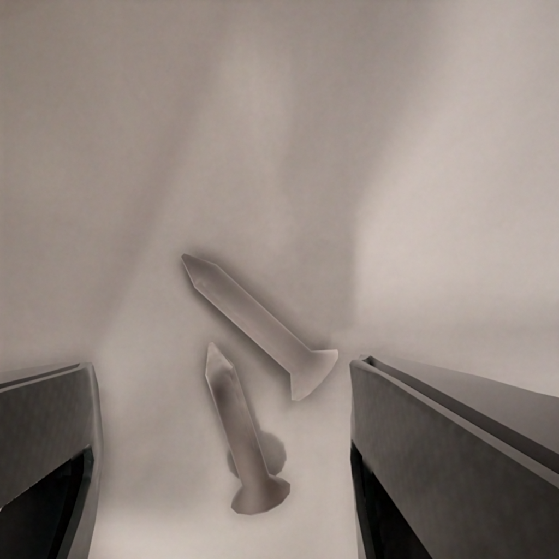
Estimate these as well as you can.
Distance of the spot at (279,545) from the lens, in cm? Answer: Roughly 10.5cm
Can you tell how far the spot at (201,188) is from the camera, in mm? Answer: Roughly 86mm
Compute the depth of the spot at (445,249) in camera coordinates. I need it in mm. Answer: Roughly 89mm
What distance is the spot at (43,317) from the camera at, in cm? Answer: Roughly 9.2cm
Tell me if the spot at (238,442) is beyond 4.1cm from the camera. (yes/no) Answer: Yes
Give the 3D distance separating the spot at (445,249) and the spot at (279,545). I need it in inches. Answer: Roughly 2.2in
